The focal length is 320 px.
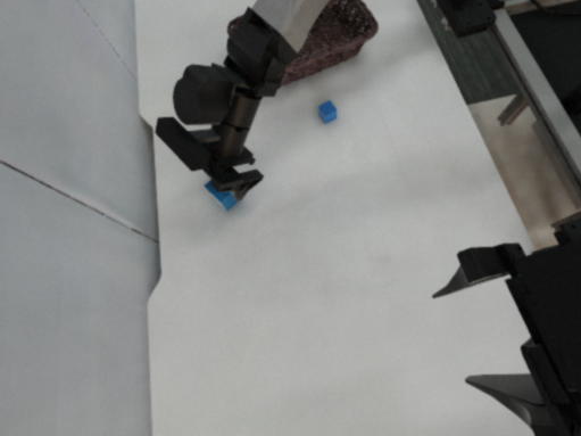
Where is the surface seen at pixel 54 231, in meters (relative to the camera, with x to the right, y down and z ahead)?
(-0.302, 0.017, 0.407)

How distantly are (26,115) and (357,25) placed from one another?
25.49 inches

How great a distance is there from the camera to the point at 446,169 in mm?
619

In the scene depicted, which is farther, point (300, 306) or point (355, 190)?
point (355, 190)

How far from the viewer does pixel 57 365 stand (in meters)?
0.366

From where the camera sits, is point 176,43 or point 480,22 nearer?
point 480,22

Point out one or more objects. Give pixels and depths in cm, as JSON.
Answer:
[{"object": "small blue block", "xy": [328, 112], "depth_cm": 65.2}]

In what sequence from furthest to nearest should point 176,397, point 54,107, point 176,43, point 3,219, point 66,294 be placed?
point 176,43
point 176,397
point 54,107
point 66,294
point 3,219

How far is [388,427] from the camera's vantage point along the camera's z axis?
1.605ft

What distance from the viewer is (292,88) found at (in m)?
0.716

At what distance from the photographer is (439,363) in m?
0.511

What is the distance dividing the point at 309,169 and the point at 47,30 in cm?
47.6

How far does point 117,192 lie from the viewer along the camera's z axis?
0.576 meters

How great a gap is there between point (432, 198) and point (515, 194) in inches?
16.62

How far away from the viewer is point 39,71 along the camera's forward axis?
446 millimetres

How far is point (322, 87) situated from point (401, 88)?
172 mm

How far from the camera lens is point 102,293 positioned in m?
0.474

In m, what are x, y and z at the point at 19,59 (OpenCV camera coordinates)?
(-0.353, -0.206, 0.415)
